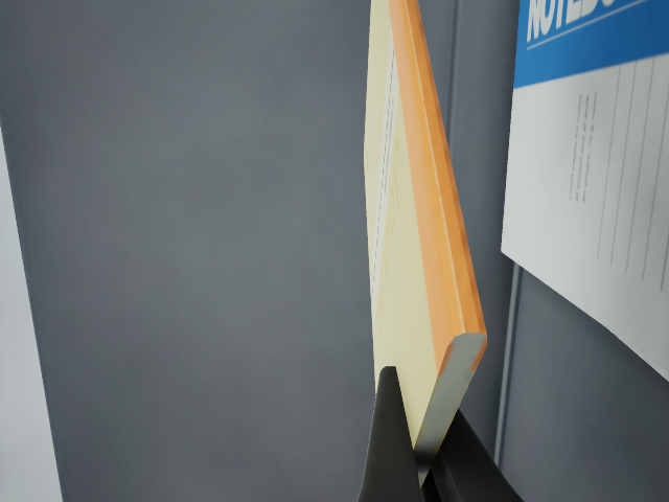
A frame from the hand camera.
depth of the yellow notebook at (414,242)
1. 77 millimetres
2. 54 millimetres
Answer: 1. 77 millimetres
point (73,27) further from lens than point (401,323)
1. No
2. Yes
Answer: 2. Yes
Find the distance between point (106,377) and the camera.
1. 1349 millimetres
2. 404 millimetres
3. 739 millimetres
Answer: 2. 404 millimetres
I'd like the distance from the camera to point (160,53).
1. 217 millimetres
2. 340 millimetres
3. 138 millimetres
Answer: 2. 340 millimetres
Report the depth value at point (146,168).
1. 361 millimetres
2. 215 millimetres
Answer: 1. 361 millimetres
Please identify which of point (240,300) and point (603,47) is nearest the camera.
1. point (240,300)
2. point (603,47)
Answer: 2. point (603,47)
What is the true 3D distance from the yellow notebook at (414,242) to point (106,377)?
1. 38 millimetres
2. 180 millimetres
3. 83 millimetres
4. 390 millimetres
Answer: 4. 390 millimetres
